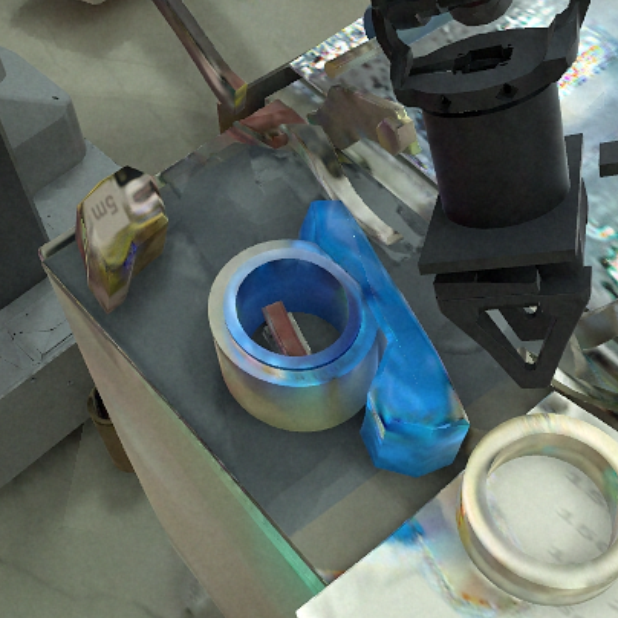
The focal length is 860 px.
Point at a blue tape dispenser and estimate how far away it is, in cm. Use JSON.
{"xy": [377, 344], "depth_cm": 51.0}
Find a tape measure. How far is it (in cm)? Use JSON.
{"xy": [121, 219], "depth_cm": 57.0}
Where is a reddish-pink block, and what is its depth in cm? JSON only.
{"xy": [273, 320], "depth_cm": 53.6}
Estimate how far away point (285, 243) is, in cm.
53.7
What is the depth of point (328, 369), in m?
0.486
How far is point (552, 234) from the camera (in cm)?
36.0
